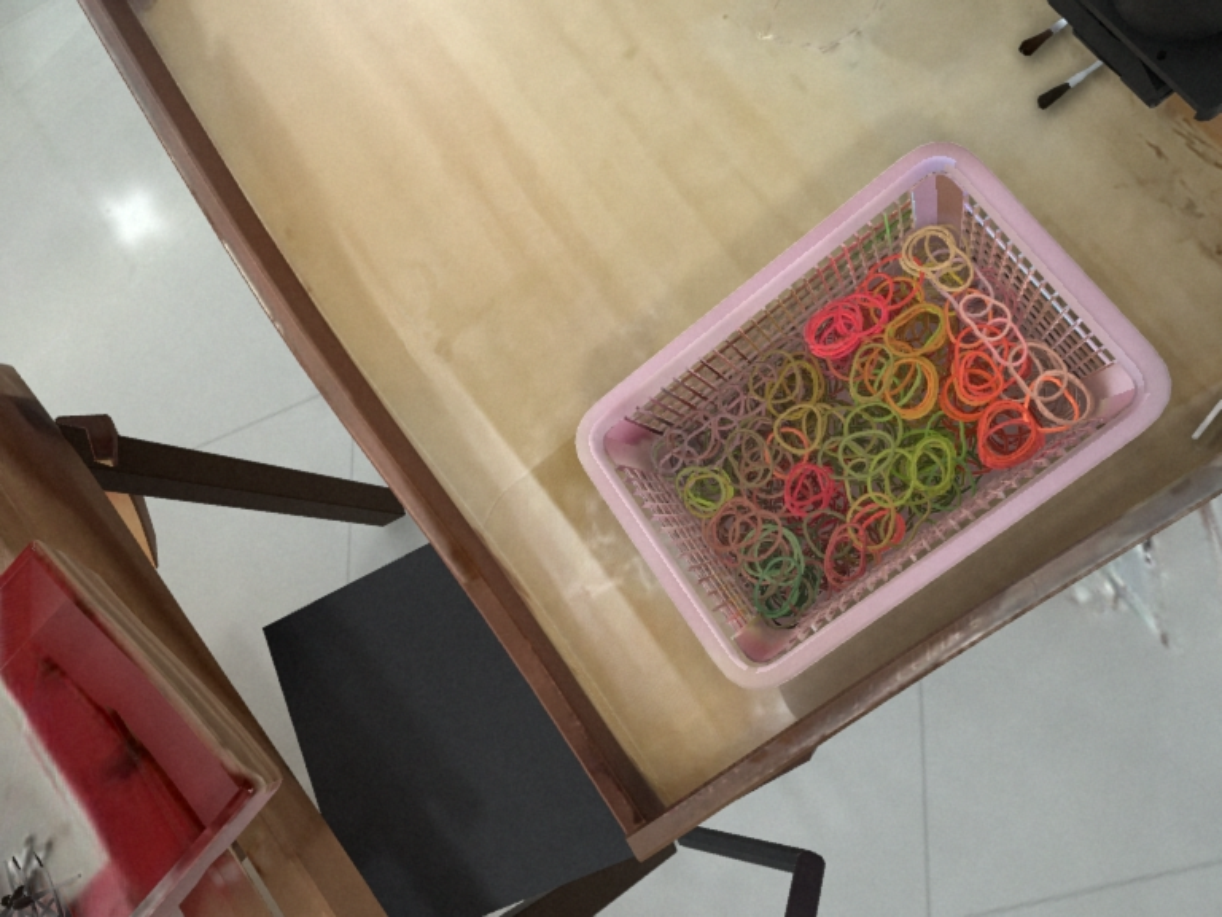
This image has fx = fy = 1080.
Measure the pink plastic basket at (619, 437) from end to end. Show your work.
Real span ~ 23.8 cm
Edges: (647, 562), (1072, 259)
Span in pixels = sqrt((1072 - 647)**2 + (562 - 259)**2) = 522 px
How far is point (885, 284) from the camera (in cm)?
54.9
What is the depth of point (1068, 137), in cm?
54.8
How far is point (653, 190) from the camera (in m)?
0.62
